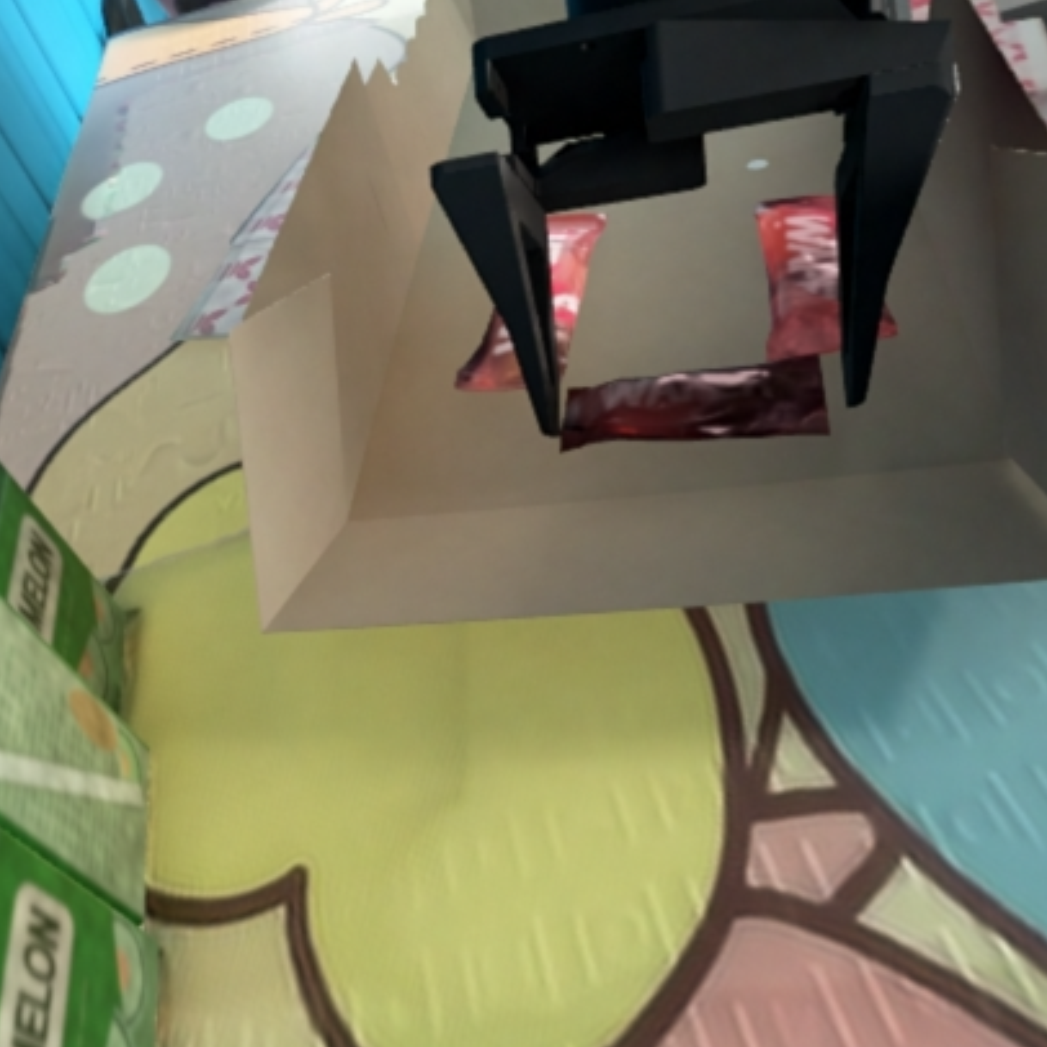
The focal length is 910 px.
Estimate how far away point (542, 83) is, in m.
0.25
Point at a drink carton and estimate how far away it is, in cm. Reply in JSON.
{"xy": [32, 1045], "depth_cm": 15.4}
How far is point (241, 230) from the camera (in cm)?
43.0
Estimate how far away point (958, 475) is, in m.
0.24
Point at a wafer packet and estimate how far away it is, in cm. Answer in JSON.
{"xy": [787, 403], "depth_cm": 26.1}
